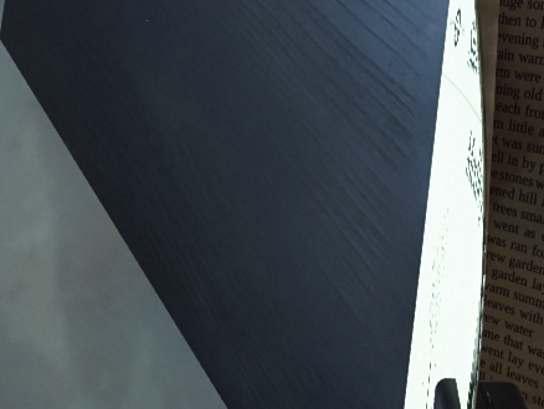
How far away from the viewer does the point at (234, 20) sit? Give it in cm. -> 40.9 cm
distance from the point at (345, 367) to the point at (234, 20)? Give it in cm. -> 15.5 cm
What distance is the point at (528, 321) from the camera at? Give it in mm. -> 218 mm
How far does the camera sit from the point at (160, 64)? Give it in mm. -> 467 mm
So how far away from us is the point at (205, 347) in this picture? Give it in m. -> 0.463 m
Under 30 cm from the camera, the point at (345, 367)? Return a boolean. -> false
